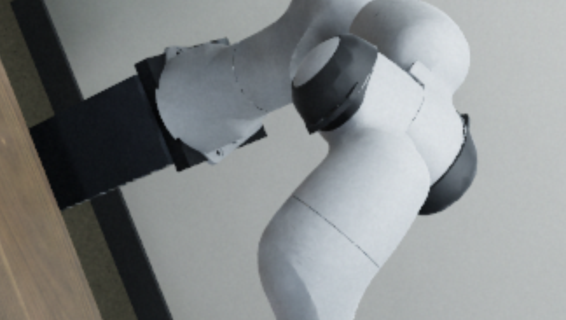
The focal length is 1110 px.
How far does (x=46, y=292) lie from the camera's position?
136.9 centimetres

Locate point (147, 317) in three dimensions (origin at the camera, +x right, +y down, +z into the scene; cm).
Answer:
(-32.1, 37.3, 264.3)

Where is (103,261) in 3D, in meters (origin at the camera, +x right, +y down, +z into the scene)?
(-0.425, 0.240, 2.636)

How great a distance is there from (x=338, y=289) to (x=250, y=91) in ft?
1.792

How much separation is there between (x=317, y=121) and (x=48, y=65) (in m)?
1.644

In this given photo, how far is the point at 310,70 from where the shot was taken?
3.649 ft

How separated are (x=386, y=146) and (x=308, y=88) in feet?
0.367

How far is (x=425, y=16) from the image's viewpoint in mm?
1187

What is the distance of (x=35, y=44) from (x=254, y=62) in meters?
1.261

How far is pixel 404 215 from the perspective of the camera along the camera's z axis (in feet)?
3.423

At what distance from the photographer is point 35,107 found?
2.614 meters

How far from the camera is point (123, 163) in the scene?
166.2 centimetres

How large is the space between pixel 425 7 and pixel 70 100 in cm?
154.2

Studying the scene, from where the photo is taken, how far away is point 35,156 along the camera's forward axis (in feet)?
4.659

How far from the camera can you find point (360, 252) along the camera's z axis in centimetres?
102.6

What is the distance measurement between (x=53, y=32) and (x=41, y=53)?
0.230 feet

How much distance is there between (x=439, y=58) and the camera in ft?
3.833

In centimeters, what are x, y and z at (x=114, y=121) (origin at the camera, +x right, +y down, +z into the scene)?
(-25.1, -5.7, 165.2)
